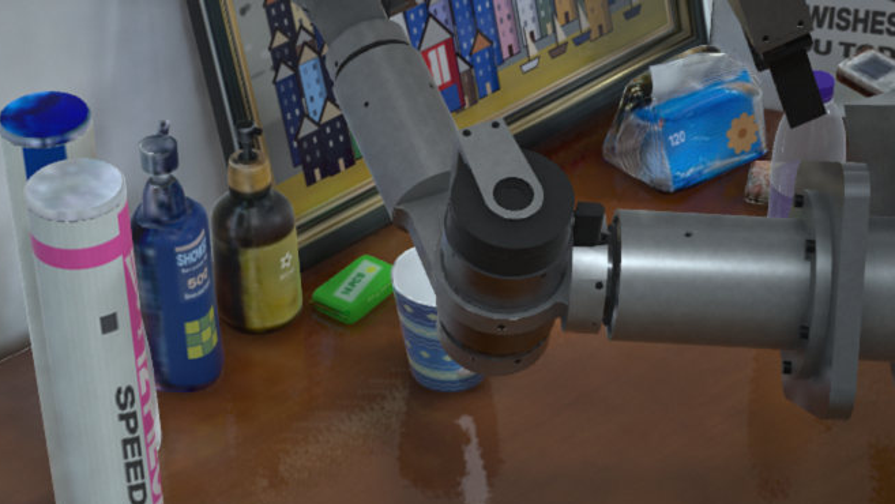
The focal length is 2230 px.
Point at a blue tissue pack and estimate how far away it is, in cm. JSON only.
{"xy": [692, 121], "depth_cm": 212.4}
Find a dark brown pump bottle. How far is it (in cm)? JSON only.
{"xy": [254, 294], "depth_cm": 195.1}
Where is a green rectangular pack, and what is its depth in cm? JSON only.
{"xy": [357, 284], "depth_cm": 201.2}
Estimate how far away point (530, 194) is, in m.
1.317
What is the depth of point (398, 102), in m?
1.478
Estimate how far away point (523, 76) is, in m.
2.199
